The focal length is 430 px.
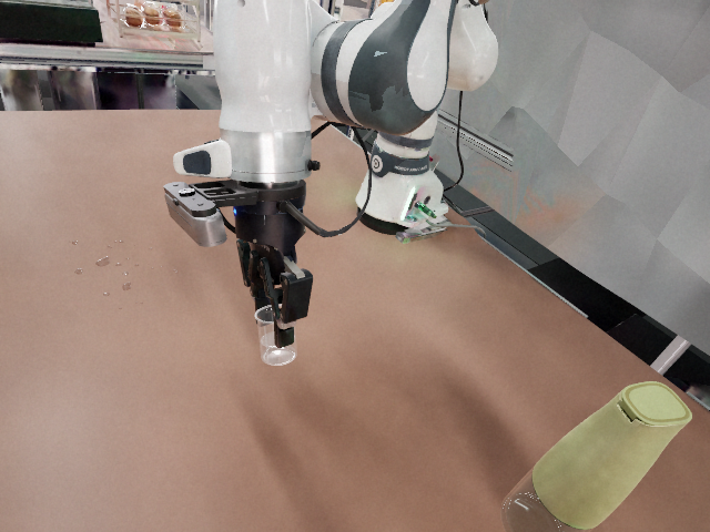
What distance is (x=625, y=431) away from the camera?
353 mm

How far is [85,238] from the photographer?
2.424 feet

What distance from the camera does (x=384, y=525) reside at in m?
0.463

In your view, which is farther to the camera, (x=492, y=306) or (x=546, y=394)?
(x=492, y=306)

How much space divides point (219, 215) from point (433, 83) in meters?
0.219

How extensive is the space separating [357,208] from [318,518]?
26.00 inches

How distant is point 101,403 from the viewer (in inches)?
20.07

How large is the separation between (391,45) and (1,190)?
818 millimetres

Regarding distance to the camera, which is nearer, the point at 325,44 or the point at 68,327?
the point at 325,44

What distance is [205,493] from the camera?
0.454m

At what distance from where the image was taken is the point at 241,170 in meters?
0.399

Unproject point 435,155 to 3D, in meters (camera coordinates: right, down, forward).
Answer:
(0.173, -0.238, 0.931)

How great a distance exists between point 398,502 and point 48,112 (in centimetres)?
122.0

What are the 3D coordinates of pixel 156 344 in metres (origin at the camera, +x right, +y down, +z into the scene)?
(-0.272, 0.107, 0.594)

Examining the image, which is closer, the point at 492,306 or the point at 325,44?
the point at 325,44

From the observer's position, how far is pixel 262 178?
39.9 cm

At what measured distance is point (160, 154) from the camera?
103.5 cm
